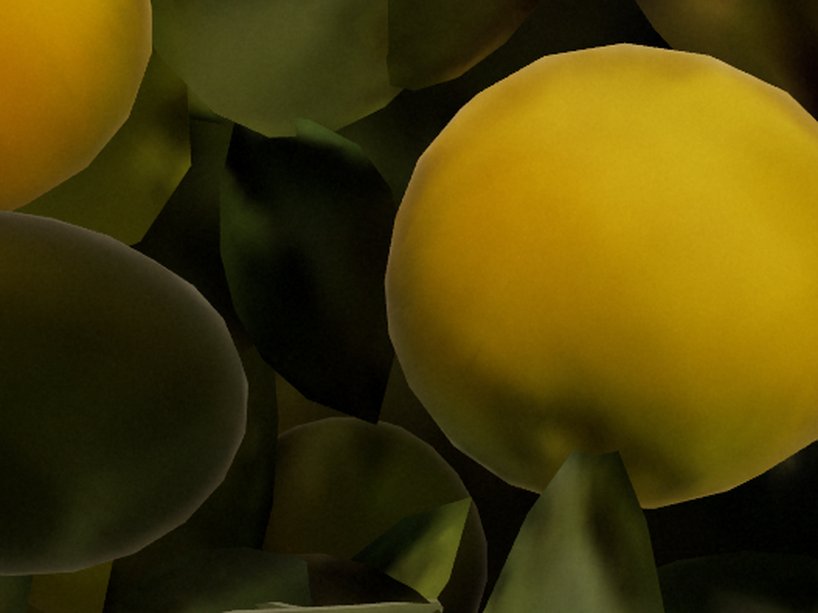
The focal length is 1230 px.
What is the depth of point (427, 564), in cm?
16.8
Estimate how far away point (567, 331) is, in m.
0.133
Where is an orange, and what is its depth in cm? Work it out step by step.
Position in the image: (758, 241)
Opposite edges: (615, 451), (672, 49)
Size in pixels = √((672 − 615)² + (451 − 49)²) = 406 px
True size ≈ 4.6 cm
Distance = focal length × true size / size in pixels = 1230 × 4.6 / 406 = 13.9 cm
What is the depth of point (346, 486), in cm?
22.5
